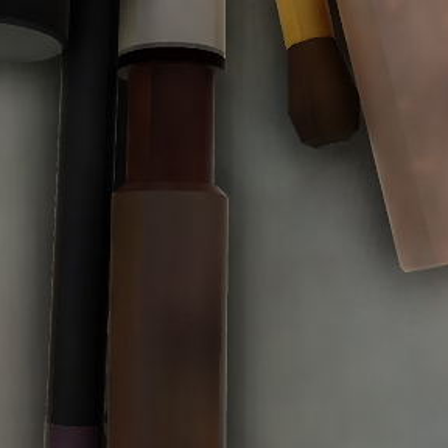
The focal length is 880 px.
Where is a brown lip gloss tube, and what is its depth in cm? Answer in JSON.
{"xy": [150, 263], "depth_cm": 10.2}
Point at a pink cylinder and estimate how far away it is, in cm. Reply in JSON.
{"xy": [425, 49], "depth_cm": 9.9}
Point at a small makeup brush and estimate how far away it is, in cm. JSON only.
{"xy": [311, 111], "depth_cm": 10.8}
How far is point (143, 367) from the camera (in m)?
0.101
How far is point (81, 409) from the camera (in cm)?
10.8
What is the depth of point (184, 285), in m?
0.101
